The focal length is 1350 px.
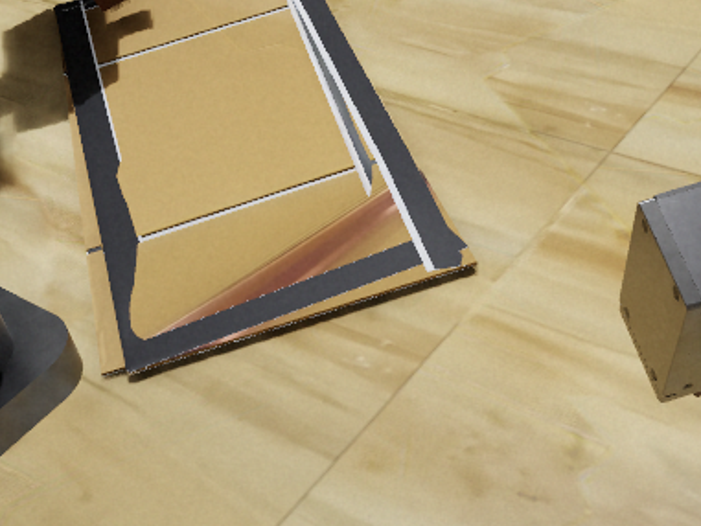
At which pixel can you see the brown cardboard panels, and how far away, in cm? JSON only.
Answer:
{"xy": [100, 308], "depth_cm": 76.4}

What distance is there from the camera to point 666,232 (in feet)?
1.464

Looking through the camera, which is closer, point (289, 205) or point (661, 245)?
point (661, 245)

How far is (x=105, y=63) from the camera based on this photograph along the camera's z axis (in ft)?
3.191

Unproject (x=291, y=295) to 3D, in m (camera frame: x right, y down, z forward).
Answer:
(-0.032, 0.017, 0.735)

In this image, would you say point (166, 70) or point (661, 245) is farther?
point (166, 70)

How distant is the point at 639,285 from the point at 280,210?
347mm

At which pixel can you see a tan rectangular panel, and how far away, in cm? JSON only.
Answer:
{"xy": [219, 70], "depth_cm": 93.0}

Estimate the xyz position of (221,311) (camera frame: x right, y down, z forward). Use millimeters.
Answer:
(-70, 26, 736)

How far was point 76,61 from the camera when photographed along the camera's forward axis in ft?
3.207

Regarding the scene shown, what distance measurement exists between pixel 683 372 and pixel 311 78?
471mm

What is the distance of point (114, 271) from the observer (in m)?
0.783

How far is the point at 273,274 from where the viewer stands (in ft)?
2.467

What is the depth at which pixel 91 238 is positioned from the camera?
0.817 m

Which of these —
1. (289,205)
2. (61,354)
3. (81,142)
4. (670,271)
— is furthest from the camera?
(81,142)

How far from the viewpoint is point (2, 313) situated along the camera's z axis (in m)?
0.304

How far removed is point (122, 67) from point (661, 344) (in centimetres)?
57.9

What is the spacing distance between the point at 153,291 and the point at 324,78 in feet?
0.694

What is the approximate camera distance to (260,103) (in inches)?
34.94
